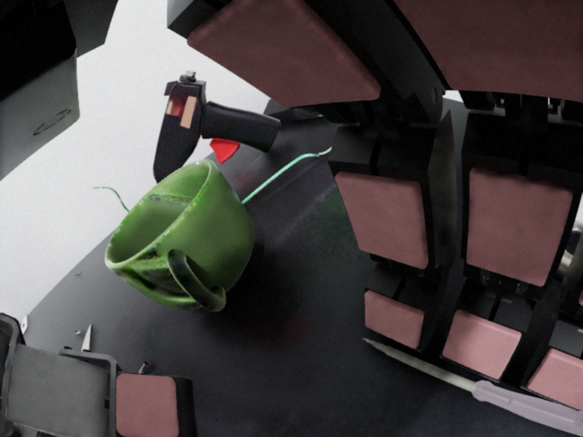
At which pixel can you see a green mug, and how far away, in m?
(212, 243), 0.146 m

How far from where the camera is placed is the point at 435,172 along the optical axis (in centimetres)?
5.8

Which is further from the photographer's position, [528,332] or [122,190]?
[122,190]

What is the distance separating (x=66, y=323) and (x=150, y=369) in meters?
0.253

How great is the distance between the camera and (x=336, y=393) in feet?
0.350

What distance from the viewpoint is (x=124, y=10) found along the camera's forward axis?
304 millimetres

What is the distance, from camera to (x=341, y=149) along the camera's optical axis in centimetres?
7.2

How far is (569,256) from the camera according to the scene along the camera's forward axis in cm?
7.8

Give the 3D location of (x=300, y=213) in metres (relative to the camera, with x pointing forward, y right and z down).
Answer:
(0.212, 0.006, -0.004)

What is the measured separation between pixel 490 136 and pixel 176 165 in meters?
0.327

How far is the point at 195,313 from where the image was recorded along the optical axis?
0.615 feet

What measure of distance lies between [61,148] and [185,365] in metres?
0.441

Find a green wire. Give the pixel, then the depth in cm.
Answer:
[306, 155], 25.5 cm

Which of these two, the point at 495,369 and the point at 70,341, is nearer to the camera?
the point at 495,369

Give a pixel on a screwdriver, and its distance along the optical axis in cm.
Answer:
(546,413), 5.1 cm

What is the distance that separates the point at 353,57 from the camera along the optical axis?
1.39 inches

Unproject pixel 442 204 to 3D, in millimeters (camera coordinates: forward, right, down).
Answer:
(66, 39, -4)

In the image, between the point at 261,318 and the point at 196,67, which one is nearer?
the point at 261,318

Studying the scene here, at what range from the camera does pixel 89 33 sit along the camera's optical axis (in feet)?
0.083

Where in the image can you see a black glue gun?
[178, 136]
